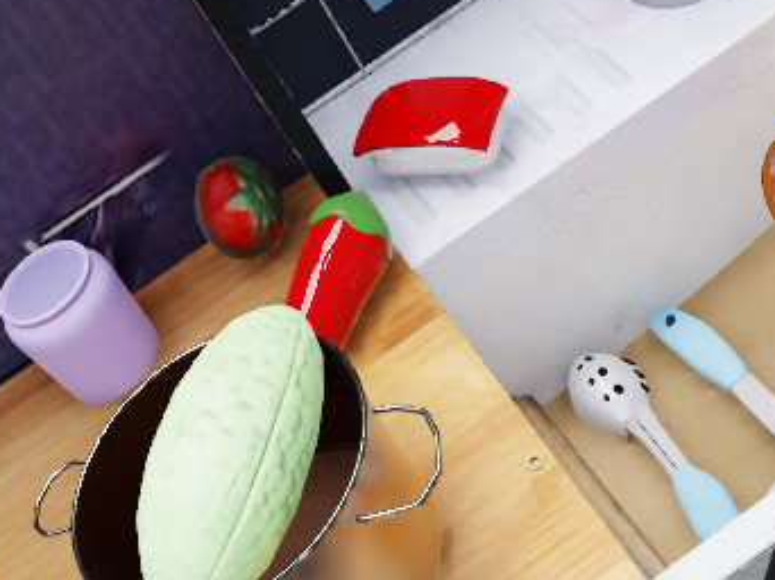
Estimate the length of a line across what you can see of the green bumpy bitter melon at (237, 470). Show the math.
Real size ~ 4.2 cm
Edge pixels: (154, 442), (300, 491)
Apparent size = sqrt((300 - 154)**2 + (491 - 442)**2) = 154 px
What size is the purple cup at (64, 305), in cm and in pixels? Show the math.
Real size ~ 6.6 cm
Edge pixels: (20, 261), (139, 380)
Apparent size = sqrt((139 - 20)**2 + (380 - 261)**2) = 168 px
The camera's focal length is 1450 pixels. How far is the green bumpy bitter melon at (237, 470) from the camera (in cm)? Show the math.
Depth = focal length * real size / apparent size = 1450 * 4.2 / 154 = 39.5 cm
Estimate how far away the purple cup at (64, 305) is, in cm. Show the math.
Depth = focal length * real size / apparent size = 1450 * 6.6 / 168 = 57.0 cm
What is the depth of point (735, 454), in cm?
53.8
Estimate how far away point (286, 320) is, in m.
0.43
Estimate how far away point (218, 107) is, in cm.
58.4
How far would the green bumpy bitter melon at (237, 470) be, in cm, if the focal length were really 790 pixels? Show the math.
Depth = focal length * real size / apparent size = 790 * 4.2 / 154 = 21.5 cm
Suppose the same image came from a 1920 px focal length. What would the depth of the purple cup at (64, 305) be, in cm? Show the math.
Depth = focal length * real size / apparent size = 1920 * 6.6 / 168 = 75.4 cm
